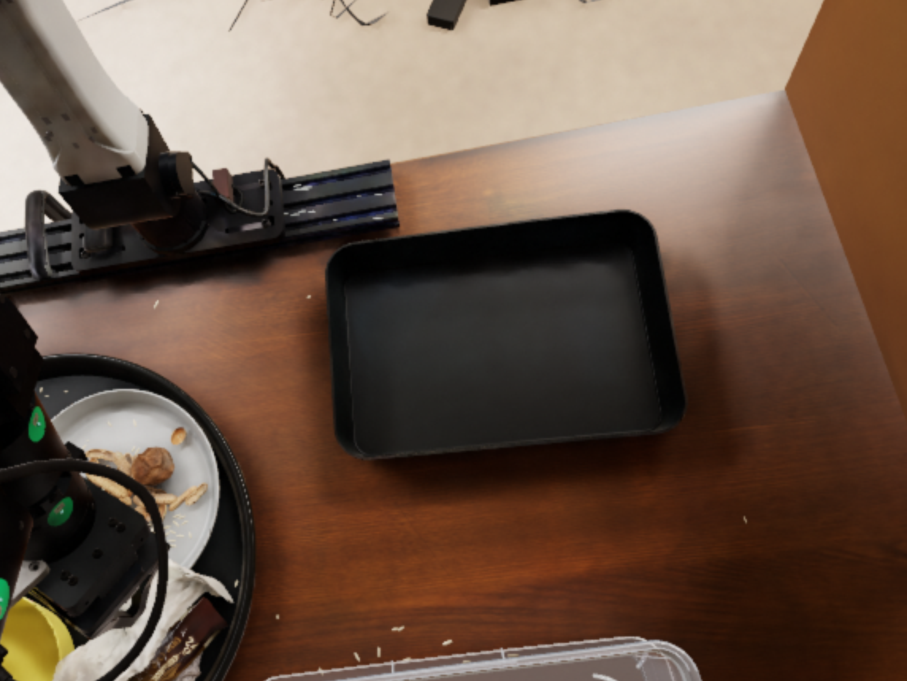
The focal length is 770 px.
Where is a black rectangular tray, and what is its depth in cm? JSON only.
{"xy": [516, 299], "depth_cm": 65.7}
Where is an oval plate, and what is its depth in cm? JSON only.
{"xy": [197, 465], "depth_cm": 65.8}
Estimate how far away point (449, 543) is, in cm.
61.5
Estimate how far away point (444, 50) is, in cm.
159.8
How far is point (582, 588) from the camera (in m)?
0.591
